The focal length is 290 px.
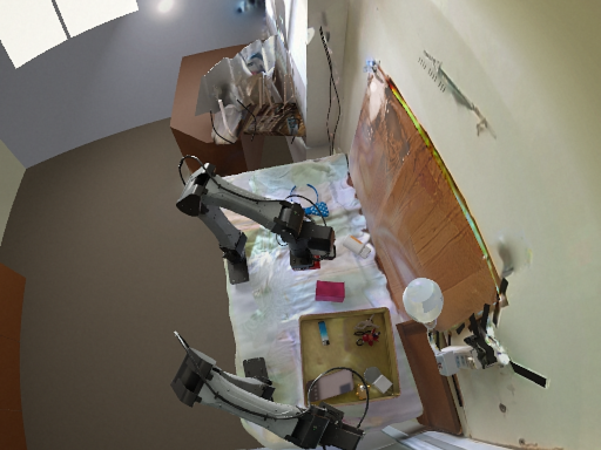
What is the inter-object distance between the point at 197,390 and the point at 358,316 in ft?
2.005

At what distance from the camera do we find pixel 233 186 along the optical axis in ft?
2.124

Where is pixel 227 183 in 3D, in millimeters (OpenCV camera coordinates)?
(-168, -95, 646)

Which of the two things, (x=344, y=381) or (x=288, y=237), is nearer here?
(x=288, y=237)

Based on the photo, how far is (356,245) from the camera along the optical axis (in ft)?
3.289

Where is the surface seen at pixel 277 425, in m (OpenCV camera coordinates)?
(-0.040, 0.354, 0.425)

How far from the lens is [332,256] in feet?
2.652

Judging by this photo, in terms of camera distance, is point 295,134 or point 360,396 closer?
point 360,396

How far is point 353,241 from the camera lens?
1.008 metres

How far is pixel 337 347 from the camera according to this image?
0.870 meters

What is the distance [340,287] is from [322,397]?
1.203ft

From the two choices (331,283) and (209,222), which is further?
(331,283)

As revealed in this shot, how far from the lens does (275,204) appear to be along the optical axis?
667mm

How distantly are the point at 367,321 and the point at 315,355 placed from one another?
203 mm

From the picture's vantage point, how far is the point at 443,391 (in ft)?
2.040

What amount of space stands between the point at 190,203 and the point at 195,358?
1.141 ft

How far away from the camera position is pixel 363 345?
0.871 m
